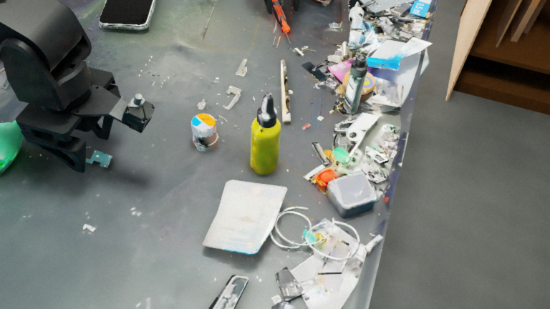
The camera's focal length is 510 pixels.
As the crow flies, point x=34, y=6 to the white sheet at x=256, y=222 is 31.4 cm.
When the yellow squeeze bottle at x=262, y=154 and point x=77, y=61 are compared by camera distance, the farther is the yellow squeeze bottle at x=262, y=154.
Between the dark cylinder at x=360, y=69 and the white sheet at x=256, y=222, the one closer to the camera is the white sheet.
